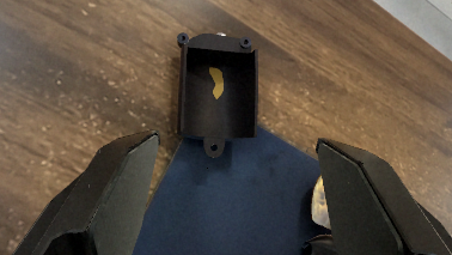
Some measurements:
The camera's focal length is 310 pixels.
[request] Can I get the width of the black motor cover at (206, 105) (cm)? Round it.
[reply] 4 cm.
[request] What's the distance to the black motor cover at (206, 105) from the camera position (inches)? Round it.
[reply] 6 in.
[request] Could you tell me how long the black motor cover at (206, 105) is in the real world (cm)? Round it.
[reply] 6 cm.
